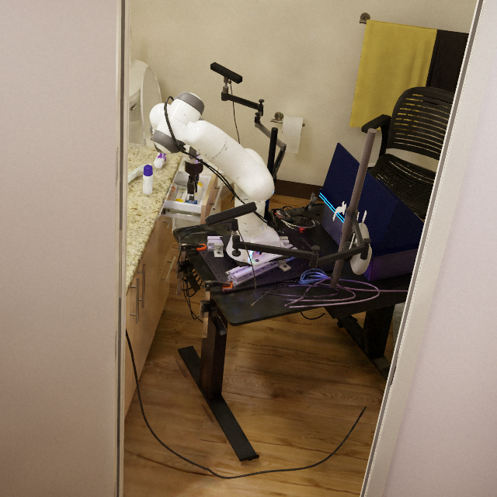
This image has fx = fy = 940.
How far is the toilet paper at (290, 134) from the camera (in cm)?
503.0
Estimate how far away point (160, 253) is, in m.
3.92
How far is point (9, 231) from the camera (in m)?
2.53
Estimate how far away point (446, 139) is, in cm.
234.9
